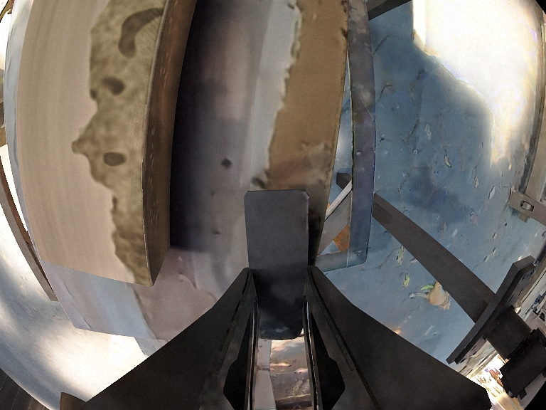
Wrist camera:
Point (362, 248): less than 20 centimetres from camera?
(a) No
(b) Yes
Answer:
a
The wooden block at pixel (118, 87): less than 3 centimetres from camera?
(a) No
(b) Yes
Answer:
a
Point (331, 309): less than 9 centimetres from camera?
(a) Yes
(b) No
Answer:
a
Point (248, 296): less than 4 centimetres from camera?
(a) No
(b) Yes
Answer:
a
Point (343, 28): less than 4 centimetres from camera?
(a) No
(b) Yes
Answer:
a
